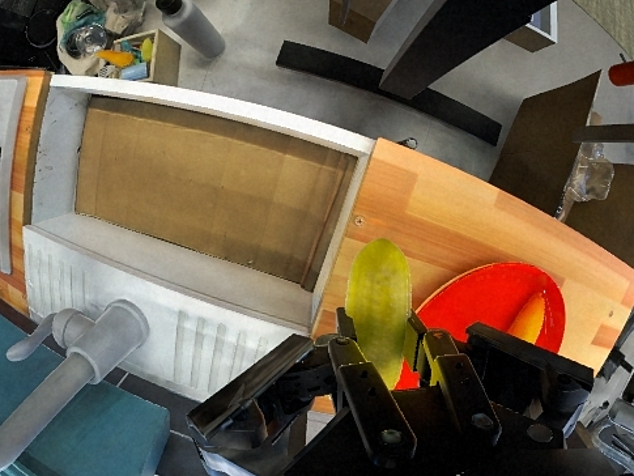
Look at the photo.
Give the depth of the faucet located at (x=75, y=374) relative to the camera. Use mm. Answer: Approx. 150 millimetres.
distance from the spot at (x=536, y=219) to the spot at (x=50, y=191) in mm? Answer: Approx. 493 millimetres.
In the actual world, the faucet located at (x=75, y=374) is how far from the spot at (x=292, y=290) in mm? Answer: Approx. 219 millimetres.
Between the spot at (x=626, y=226) and the spot at (x=204, y=175), which is further from where the shot was taken? Answer: The spot at (x=626, y=226).
Compute the depth of the spot at (x=292, y=290) in camera coordinates. Use mm. Answer: Approx. 312 millimetres.
